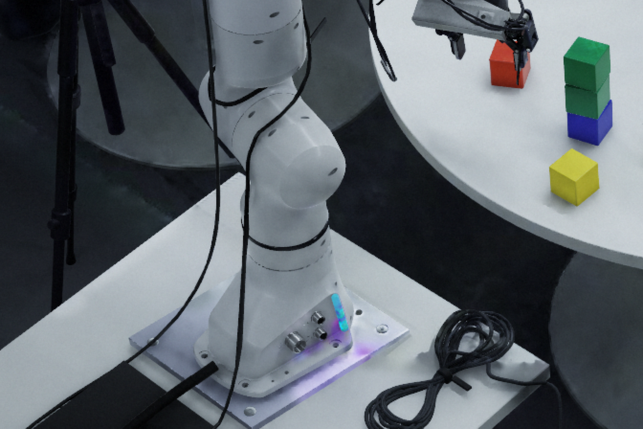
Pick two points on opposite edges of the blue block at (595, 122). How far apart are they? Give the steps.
Real span ~ 6.6 cm
Opposite edges: (567, 124), (612, 122)
Span in the image = sqrt((612 - 567)**2 + (124 - 122)**2) = 45 px
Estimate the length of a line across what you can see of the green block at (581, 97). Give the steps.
Real span ~ 6.8 cm
Opposite edges: (565, 99), (610, 96)
Span in the image = sqrt((610 - 565)**2 + (99 - 96)**2) = 45 px
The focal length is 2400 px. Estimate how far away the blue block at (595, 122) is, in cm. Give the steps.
Depth = focal length * real span / span in the image = 2400 * 6.6 / 45 = 352.0 cm
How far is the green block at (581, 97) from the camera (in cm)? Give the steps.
Depth = focal length * real span / span in the image = 2400 * 6.8 / 45 = 362.7 cm
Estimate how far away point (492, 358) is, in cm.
314.0
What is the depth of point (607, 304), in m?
4.207
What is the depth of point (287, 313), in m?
3.122
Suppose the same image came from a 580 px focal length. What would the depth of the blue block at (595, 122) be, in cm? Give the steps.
Depth = focal length * real span / span in the image = 580 * 6.6 / 45 = 85.1 cm
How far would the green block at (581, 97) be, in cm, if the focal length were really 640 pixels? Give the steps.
Depth = focal length * real span / span in the image = 640 * 6.8 / 45 = 96.7 cm
